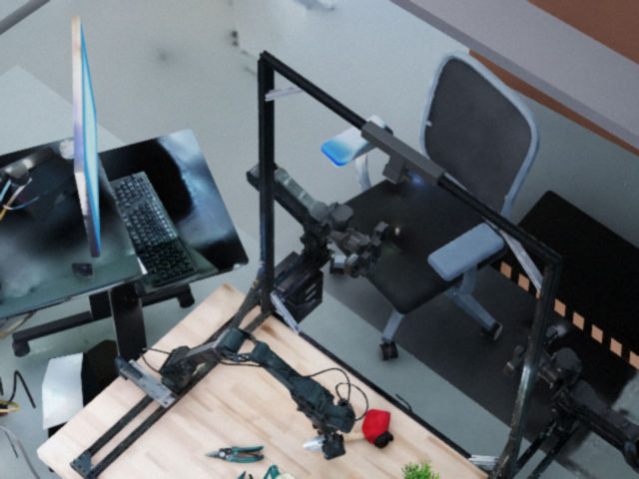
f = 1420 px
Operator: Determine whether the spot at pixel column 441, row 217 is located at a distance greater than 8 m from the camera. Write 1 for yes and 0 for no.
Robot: 0
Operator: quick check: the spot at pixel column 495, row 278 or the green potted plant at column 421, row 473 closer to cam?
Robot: The green potted plant at column 421, row 473
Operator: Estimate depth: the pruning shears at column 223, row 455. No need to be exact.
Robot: Approximately 3.9 m
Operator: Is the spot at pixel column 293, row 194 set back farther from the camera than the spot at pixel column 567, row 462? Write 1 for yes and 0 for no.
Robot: 0
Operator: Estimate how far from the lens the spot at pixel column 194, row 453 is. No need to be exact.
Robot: Approximately 3.9 m
